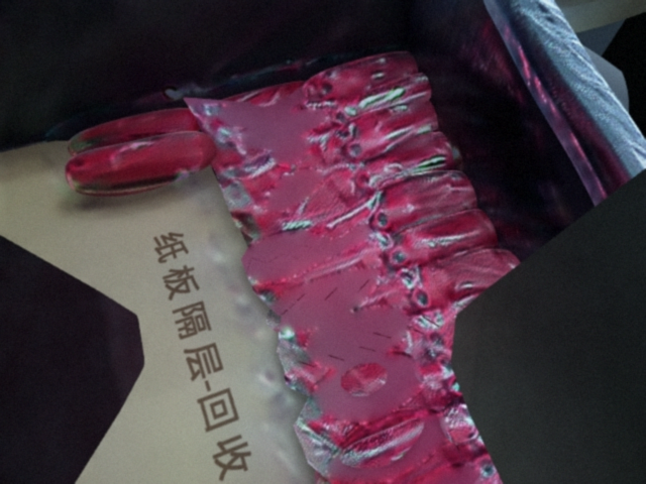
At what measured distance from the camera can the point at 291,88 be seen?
0.50 m

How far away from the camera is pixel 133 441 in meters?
0.37

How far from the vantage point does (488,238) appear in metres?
0.44

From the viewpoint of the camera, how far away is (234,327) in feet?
1.33

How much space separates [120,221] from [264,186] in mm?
128

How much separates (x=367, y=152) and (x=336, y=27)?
119 mm

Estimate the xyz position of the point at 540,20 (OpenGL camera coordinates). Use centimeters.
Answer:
(14.6, 14.8, -34.7)

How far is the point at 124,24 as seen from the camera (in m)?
0.40

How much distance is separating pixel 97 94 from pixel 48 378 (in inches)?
16.89

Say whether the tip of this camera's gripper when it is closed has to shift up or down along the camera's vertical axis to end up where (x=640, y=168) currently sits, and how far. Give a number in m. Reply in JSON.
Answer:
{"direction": "up", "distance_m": 0.062}

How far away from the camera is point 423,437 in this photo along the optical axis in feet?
1.20

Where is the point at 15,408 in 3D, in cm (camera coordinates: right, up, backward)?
(-3.7, -2.0, -6.3)

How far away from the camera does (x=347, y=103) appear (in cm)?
48.6

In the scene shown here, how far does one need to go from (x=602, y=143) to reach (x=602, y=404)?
1.000 ft

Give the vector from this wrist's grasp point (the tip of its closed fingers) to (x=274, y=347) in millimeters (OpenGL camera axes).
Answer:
(-33, -62, -296)

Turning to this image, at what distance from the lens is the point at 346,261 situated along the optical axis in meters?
0.42

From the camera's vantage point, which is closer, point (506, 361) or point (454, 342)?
point (506, 361)

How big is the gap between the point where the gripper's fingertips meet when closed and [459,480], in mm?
303

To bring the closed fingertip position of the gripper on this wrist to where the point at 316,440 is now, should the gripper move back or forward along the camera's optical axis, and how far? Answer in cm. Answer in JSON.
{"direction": "forward", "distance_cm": 25.6}

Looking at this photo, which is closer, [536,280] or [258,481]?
[536,280]

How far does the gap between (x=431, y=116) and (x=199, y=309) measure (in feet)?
0.90

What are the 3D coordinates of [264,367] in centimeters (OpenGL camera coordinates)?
(-4.4, -9.5, -39.1)

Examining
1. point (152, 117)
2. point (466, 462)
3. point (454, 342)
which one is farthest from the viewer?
point (152, 117)

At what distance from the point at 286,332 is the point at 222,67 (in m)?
0.24

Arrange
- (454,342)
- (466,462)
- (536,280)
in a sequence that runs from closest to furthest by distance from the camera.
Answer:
(536,280), (454,342), (466,462)

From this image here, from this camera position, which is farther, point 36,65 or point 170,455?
point 36,65

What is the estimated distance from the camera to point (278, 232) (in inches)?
16.81
